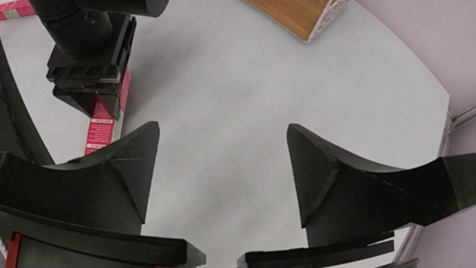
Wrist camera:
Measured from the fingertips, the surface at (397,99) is 42.4 centimeters away.
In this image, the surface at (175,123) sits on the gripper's left.
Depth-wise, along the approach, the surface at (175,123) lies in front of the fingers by 9.8 centimeters.
